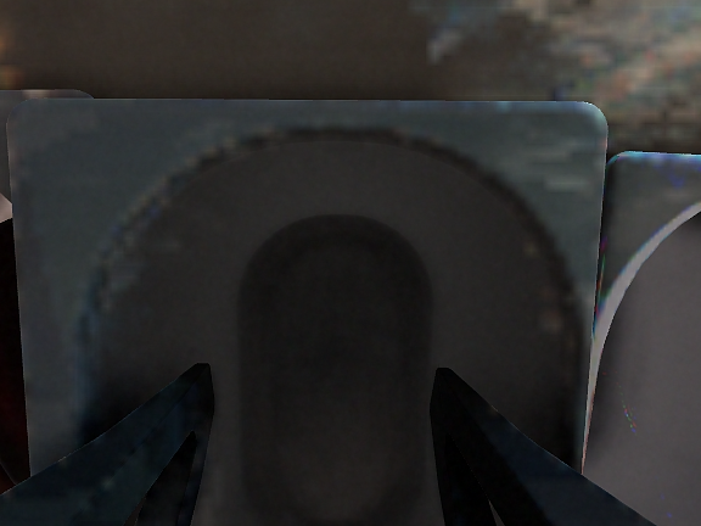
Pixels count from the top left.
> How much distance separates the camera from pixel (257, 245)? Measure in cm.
Approximately 16 centimeters.
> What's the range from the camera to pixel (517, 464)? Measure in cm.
Approximately 7 centimeters.
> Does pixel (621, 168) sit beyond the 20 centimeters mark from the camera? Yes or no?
No.
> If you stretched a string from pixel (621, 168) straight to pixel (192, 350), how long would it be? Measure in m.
Approximately 0.11 meters.
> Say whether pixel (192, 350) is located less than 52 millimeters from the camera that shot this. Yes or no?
No.
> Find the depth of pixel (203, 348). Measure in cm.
Approximately 13 centimeters.
